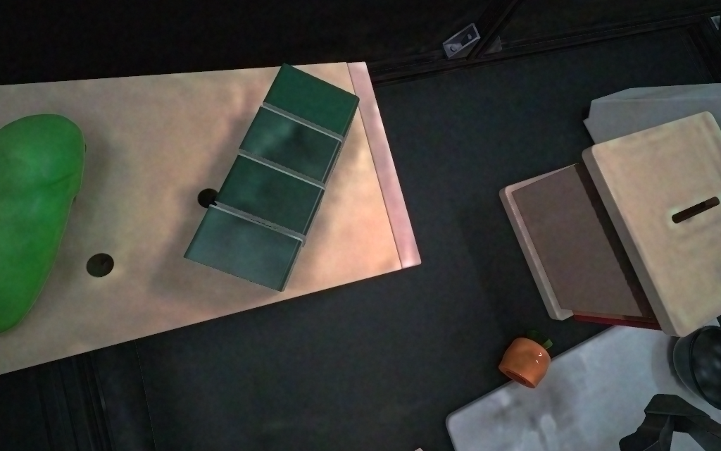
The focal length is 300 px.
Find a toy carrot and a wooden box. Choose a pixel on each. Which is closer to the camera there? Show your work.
Toy carrot: at (530, 366), depth ≈ 26.2 cm
Wooden box: at (644, 222), depth ≈ 22.1 cm
Compare the depths: 22.1 < 26.2
Closer to the camera: wooden box
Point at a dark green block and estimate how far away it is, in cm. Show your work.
Position in the image: (270, 266)
Edge pixels: (196, 230), (293, 267)
Apparent size = √((293 − 196)² + (267 − 230)²) = 104 px
Physical size ≈ 3.7 cm
Distance = focal length × physical size / apparent size = 300 × 3.7 / 104 = 10.7 cm
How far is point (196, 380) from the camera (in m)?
0.235
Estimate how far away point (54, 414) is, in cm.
19.9
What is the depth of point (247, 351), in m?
0.247
